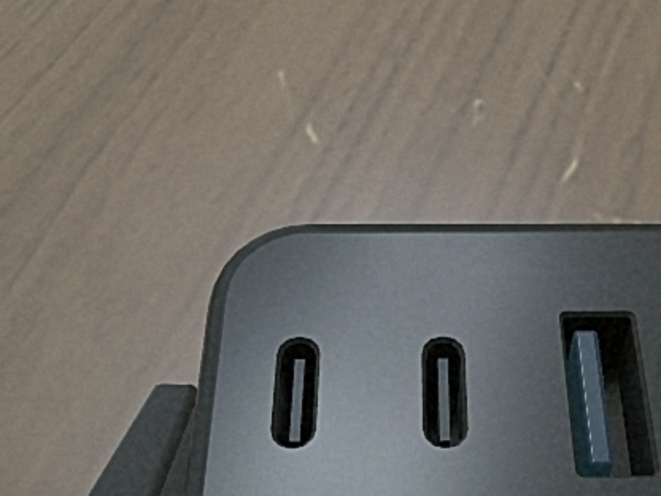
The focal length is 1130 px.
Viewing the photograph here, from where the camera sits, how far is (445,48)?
0.815ft

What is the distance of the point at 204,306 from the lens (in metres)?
0.210

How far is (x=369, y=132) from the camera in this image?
234 millimetres

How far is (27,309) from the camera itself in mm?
212

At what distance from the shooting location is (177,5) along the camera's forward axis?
0.260m

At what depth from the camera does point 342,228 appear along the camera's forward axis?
0.298 ft

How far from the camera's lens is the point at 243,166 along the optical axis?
0.230m

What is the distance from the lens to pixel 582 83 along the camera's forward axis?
0.789 ft

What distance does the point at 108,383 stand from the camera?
201 millimetres
